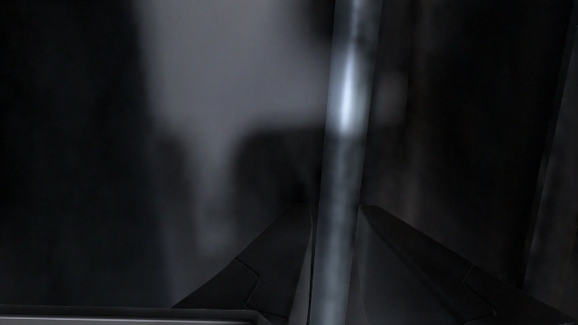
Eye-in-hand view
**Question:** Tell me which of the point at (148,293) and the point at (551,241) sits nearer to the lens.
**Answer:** The point at (551,241)

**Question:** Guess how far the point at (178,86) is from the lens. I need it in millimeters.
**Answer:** 89 mm

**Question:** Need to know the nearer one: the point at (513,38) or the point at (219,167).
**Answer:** The point at (513,38)

